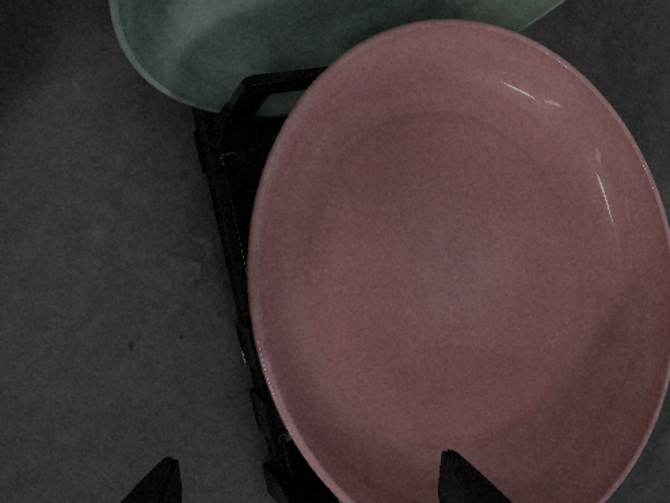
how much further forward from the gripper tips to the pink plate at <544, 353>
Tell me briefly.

About 12.4 cm.

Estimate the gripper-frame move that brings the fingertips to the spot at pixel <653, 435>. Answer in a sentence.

The fingertips will meet the spot at pixel <653, 435> after a gripper-frame move of 25.7 cm to the right, 19.3 cm down and 23.1 cm forward.

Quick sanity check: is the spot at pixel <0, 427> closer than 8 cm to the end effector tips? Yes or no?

no

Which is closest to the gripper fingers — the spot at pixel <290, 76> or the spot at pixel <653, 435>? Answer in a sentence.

It's the spot at pixel <290, 76>.

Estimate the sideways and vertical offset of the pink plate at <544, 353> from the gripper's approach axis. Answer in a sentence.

The gripper should go 10.7 cm to the right and 5.5 cm down.

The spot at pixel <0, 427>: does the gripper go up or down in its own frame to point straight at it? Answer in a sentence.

To aim directly at the spot at pixel <0, 427>, the end effector must shift, in its own frame, down.

